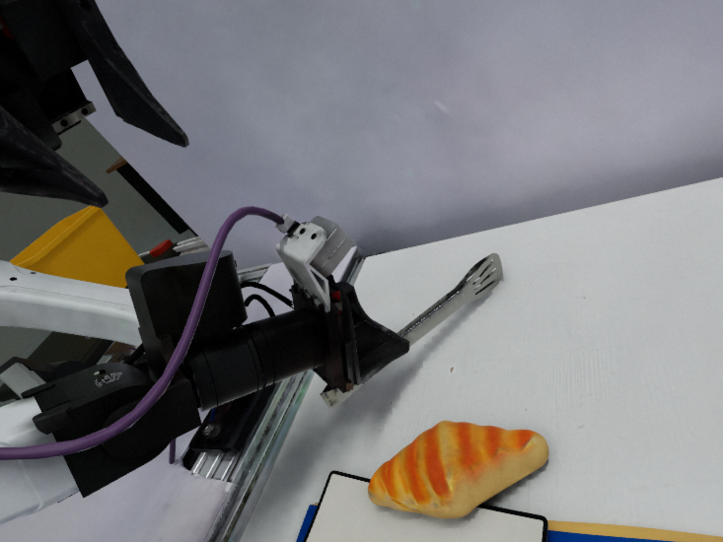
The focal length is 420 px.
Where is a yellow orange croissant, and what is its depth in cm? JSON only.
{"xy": [437, 488], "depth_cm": 32.8}
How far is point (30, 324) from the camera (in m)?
0.466
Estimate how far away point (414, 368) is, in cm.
50.6
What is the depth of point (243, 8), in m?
0.544
